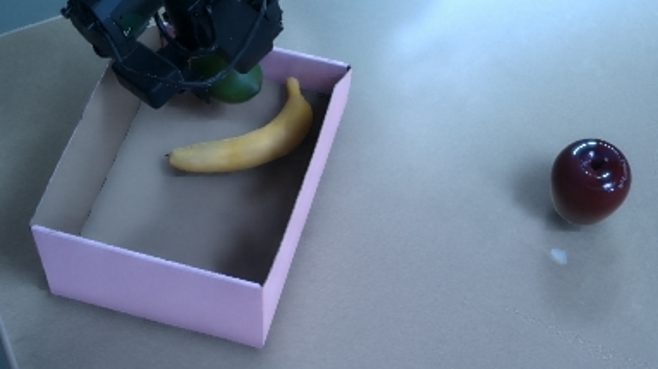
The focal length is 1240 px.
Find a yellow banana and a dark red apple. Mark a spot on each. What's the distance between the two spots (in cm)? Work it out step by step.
Yellow banana: pixel (277, 134), depth ≈ 121.7 cm
Dark red apple: pixel (603, 177), depth ≈ 114.4 cm
Offset in the image plane ≈ 30.6 cm
Depth offset = 121.7 - 114.4 = 7.3 cm
Distance = √(offset in the image plane² + depth offset²) = √(30.6² + 7.3²) = 31.5 cm
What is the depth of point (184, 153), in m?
1.206
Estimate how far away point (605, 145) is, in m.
1.166
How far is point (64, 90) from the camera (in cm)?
129.1
